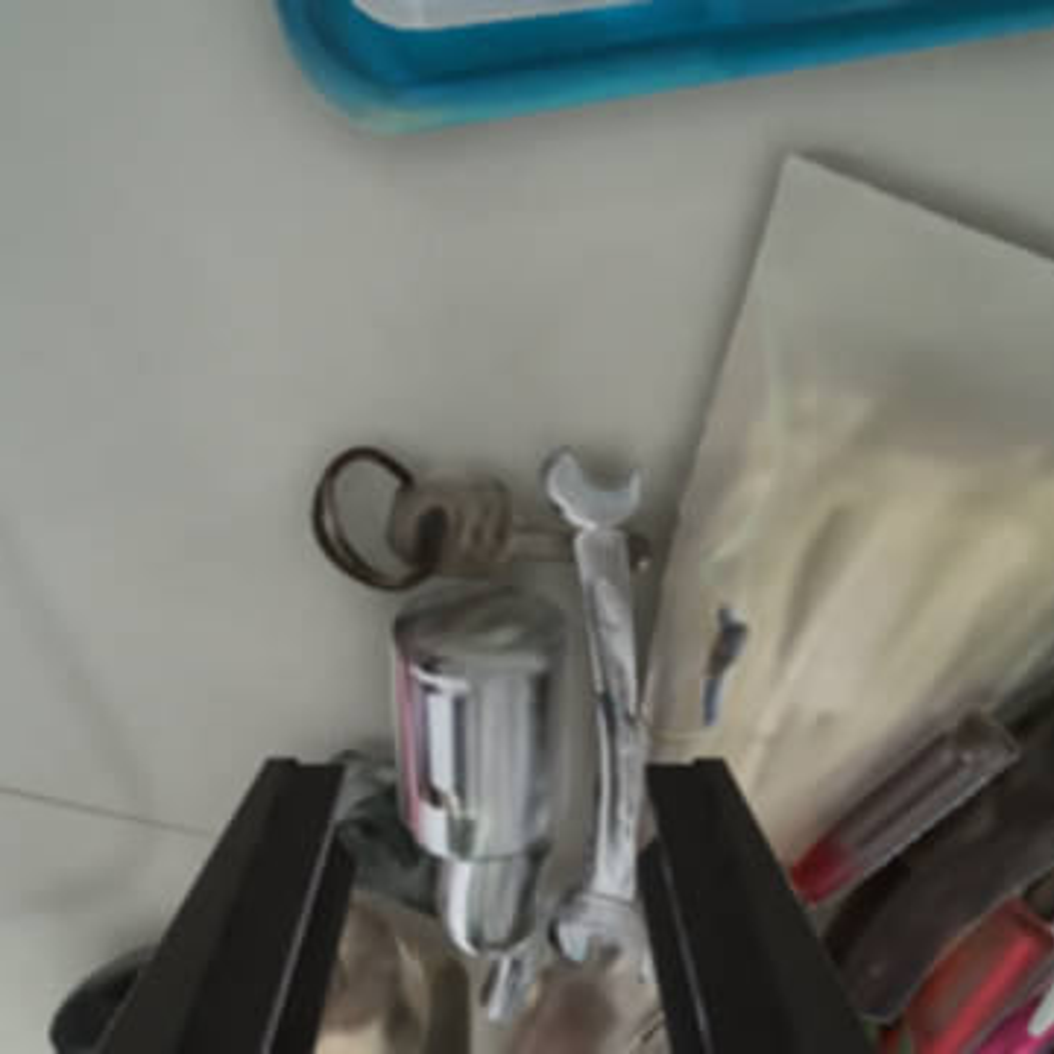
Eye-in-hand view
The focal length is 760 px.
The chrome pipe fitting — how wide is it in reality? I need it in cm.
Somewhere near 3.1 cm.
